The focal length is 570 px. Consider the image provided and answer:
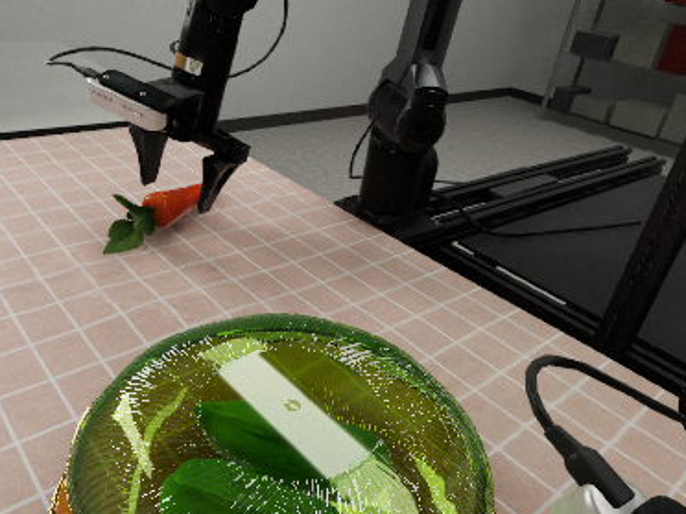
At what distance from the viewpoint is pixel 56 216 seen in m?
0.63

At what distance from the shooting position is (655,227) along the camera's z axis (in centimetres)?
57.1

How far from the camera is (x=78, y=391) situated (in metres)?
0.40

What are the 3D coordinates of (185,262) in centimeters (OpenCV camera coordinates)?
(-16.5, 0.6, 58.0)

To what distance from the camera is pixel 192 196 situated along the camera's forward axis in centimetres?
66.9

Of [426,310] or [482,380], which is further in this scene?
[426,310]

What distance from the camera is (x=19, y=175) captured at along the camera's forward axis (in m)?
0.70

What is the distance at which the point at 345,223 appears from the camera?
28.44 inches

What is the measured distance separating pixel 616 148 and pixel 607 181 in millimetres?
243

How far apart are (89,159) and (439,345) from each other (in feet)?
1.85

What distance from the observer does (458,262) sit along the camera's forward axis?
0.78 m

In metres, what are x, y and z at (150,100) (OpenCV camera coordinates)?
(-0.180, -0.147, 0.517)

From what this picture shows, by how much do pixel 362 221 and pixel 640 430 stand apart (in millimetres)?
383

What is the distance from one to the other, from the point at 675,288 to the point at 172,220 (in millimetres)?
652

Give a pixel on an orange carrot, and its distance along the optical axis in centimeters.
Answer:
(161, 205), 61.9 centimeters

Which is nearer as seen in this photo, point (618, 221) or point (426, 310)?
point (426, 310)

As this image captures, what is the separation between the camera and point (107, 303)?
0.50 metres

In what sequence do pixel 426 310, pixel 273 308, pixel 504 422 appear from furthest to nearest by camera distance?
pixel 426 310 → pixel 273 308 → pixel 504 422
